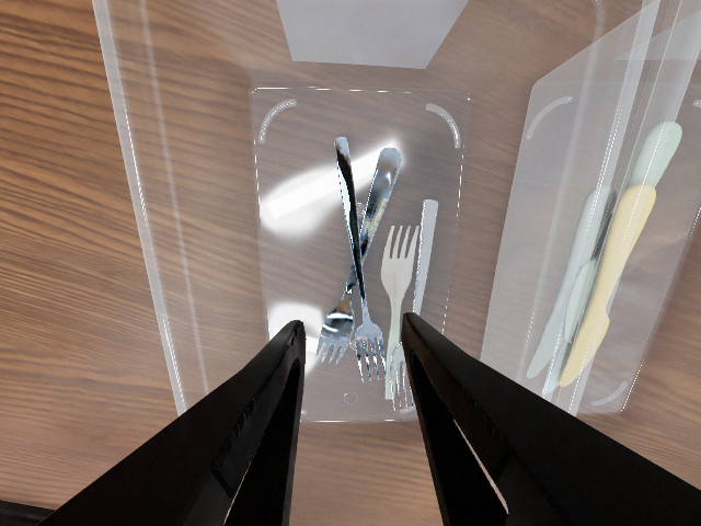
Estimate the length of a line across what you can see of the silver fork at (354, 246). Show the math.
Real size ≈ 16.1 cm
Edges: (339, 137), (368, 337)
Size in pixels = sqrt((368 - 339)^2 + (337 - 137)^2) = 202 px
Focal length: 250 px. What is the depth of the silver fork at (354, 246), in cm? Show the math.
Depth = focal length * real size / size in pixels = 250 * 16.1 / 202 = 19.9 cm
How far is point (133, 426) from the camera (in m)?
0.248
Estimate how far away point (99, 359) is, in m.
0.227
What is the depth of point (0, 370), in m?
0.227
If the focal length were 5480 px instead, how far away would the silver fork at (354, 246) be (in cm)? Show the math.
Depth = focal length * real size / size in pixels = 5480 * 16.1 / 202 = 436.8 cm
